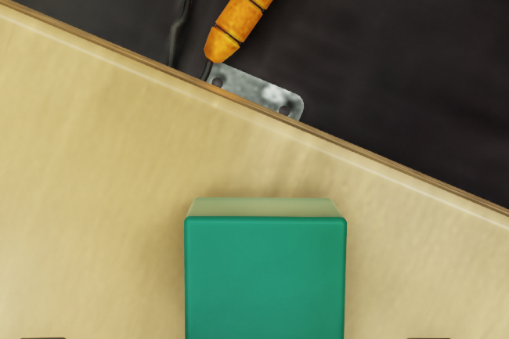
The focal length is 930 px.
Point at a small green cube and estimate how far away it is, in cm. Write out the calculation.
Location: (237, 280)
Opposite edges: (184, 283), (345, 284)
Apparent span = sqrt((345 - 184)**2 + (284 - 283)**2) = 161 px
Physical span ~ 2.5 cm
Depth = focal length * physical span / apparent span = 930 * 2.5 / 161 = 14.4 cm
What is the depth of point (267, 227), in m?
0.145
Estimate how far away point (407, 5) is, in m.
0.855
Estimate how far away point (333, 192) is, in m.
0.170
